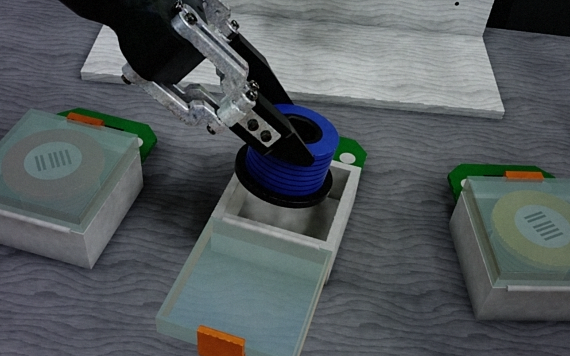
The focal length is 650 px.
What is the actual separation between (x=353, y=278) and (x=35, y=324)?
7.40 inches

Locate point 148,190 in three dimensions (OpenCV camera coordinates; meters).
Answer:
(-0.093, 0.009, 0.442)

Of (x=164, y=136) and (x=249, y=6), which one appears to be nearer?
(x=164, y=136)

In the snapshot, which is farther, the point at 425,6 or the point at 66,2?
the point at 425,6

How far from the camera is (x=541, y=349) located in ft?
1.23

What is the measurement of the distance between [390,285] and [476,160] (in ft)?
0.48

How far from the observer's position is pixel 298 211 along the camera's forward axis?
17.08 inches

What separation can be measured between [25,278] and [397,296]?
224mm

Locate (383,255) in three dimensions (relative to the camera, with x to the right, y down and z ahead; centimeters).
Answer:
(6.4, 5.0, 41.6)

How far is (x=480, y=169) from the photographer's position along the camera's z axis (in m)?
0.45

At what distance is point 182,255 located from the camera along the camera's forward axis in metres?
0.40

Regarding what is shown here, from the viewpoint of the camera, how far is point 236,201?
41.5 cm

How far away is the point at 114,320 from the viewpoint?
0.37 m

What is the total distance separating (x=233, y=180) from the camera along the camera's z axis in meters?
0.41

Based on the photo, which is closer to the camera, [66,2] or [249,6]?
[66,2]

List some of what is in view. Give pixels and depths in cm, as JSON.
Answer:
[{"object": "clamshell box", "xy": [47, 186], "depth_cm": 37.4}]

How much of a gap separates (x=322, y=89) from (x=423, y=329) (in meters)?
0.22

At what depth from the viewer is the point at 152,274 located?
15.44 inches
